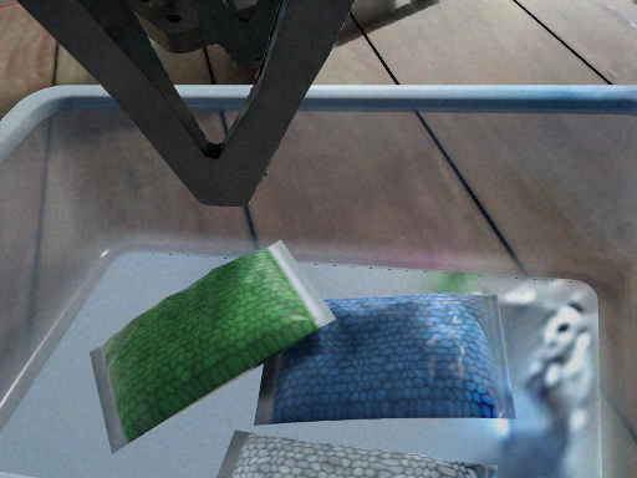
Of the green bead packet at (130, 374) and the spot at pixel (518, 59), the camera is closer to the green bead packet at (130, 374).
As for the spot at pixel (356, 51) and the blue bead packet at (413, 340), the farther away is the spot at pixel (356, 51).
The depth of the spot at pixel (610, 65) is thirty-four centimetres.
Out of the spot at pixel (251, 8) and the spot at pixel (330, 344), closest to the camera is the spot at pixel (330, 344).
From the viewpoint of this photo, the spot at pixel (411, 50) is thirty-seven centimetres away.
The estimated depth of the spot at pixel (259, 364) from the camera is twenty-one centimetres.
